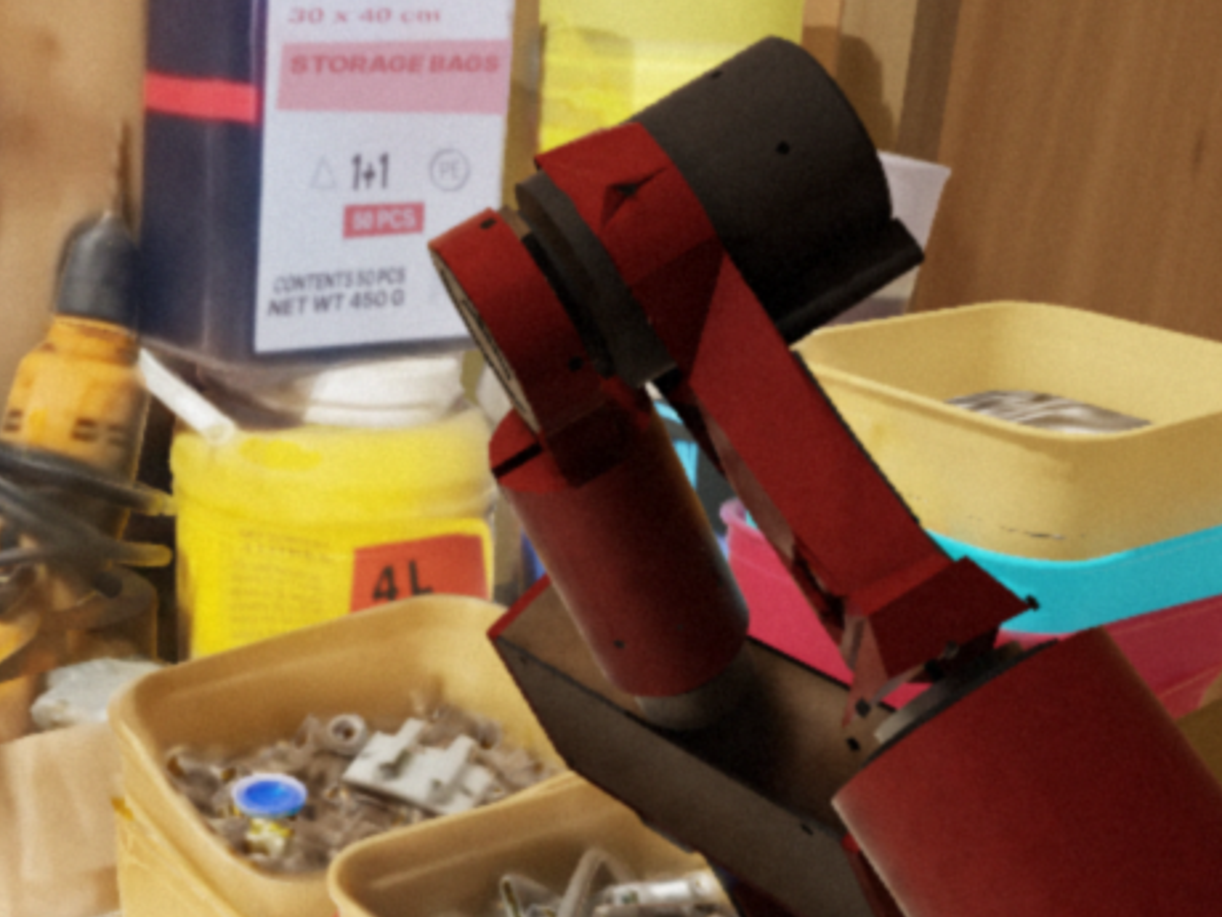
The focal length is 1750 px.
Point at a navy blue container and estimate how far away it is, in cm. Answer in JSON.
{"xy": [288, 136], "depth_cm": 78.1}
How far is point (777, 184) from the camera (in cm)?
41.3
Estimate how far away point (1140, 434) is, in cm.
60.3
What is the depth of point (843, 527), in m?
0.391
